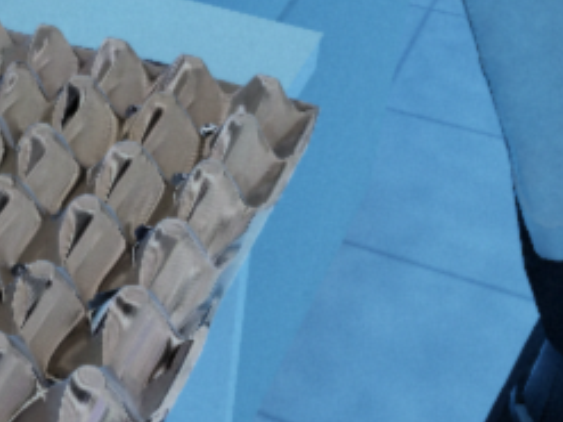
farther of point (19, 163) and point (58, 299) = point (19, 163)
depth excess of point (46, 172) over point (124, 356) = 9.4 centimetres
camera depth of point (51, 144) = 54.1 centimetres
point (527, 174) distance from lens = 33.9 centimetres
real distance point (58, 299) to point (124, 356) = 4.5 centimetres
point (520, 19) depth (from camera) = 30.2 centimetres
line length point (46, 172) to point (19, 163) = 2.0 centimetres
